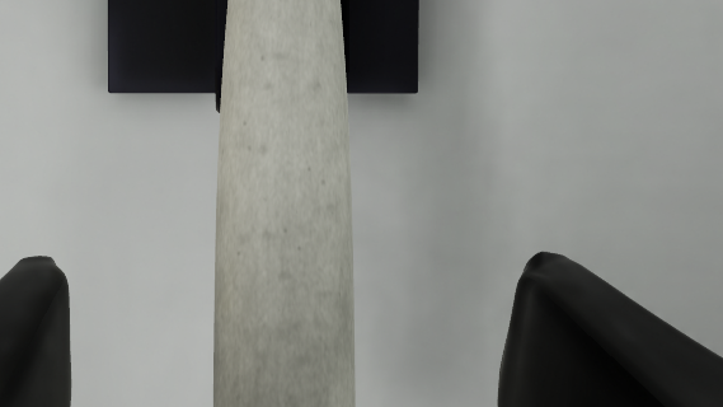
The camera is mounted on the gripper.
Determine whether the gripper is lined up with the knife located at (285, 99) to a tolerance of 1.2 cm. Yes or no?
No

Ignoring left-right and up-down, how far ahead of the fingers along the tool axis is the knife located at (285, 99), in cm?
1.7 cm

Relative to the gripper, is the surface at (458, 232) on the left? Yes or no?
No

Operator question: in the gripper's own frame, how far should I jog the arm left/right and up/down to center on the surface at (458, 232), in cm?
Right: 5.0 cm, down: 5.5 cm

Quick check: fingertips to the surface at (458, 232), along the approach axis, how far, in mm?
146 mm

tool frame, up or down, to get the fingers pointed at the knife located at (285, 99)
Up

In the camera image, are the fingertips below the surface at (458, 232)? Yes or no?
Yes

